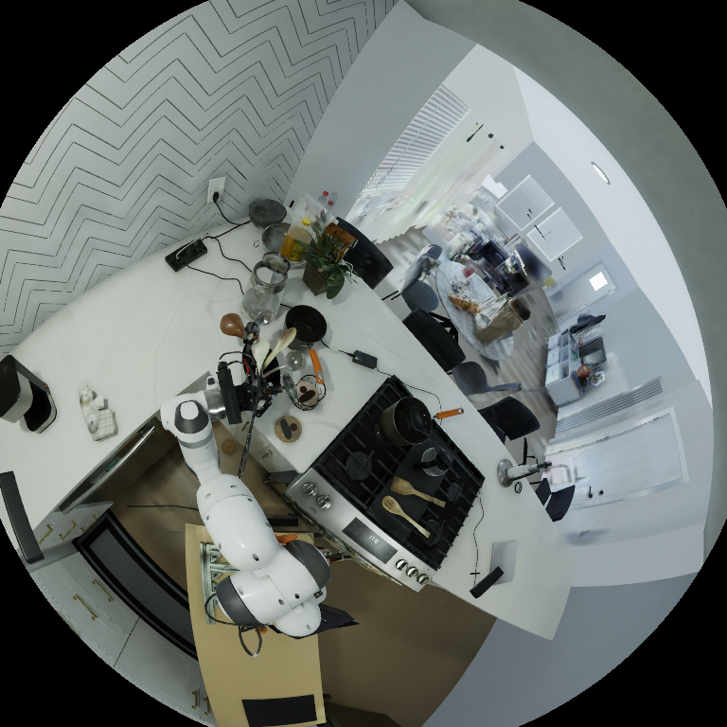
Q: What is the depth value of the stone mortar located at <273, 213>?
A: 123.6 cm
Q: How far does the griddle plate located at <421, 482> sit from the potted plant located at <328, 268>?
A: 99.1 cm
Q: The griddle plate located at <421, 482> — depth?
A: 108.0 cm
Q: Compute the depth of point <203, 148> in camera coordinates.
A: 65.8 cm
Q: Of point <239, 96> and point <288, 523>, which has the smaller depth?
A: Point <239, 96>
